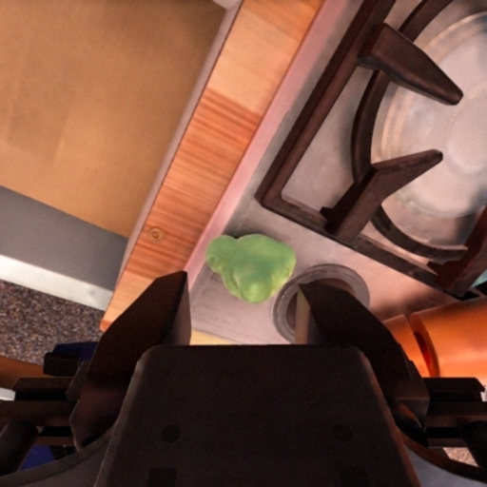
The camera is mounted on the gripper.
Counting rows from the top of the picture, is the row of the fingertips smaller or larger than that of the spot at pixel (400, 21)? larger
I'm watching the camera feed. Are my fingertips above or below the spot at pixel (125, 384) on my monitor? above
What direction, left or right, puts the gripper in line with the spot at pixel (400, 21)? right
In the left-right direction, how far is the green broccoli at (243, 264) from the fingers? left 0.1cm
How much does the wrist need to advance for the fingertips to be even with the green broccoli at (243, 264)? about 2.1cm
